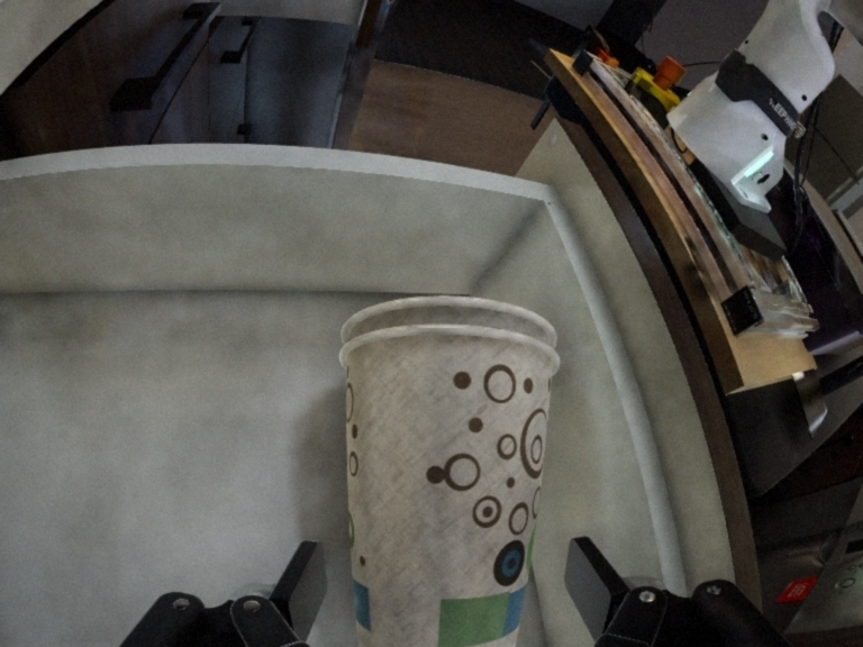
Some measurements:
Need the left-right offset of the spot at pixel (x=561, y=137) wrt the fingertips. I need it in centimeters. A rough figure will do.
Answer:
6 cm to the right.
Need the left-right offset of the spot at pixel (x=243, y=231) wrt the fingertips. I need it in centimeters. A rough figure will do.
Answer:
9 cm to the left.
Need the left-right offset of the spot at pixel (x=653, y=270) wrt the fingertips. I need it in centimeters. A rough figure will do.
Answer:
8 cm to the right.
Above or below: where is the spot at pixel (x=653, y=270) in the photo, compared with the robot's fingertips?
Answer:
Above.
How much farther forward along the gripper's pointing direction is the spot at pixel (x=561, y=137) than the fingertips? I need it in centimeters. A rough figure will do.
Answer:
4 cm.
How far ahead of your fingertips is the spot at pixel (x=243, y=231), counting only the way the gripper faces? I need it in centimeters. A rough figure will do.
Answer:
2 cm.
